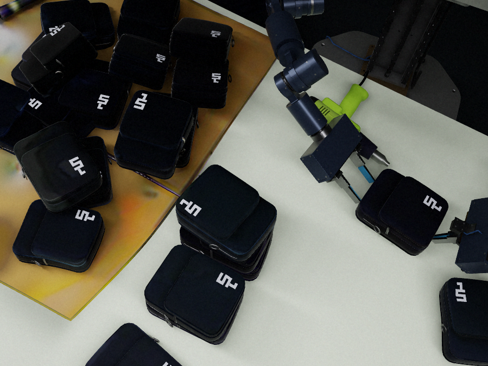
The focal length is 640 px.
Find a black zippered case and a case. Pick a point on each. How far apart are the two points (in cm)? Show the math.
Black zippered case: pixel (59, 175), depth ≈ 134.1 cm
Case: pixel (185, 296), depth ≈ 124.0 cm
Offset across the image ≈ 36.2 cm
Depth offset = 134.1 - 124.0 = 10.1 cm
Distance = √(offset across the image² + depth offset²) = √(36.2² + 10.1²) = 37.6 cm
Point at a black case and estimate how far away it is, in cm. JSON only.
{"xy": [191, 39], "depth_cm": 155.3}
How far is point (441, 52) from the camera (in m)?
2.772
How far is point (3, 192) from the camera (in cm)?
144.5
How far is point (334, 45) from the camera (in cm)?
221.1
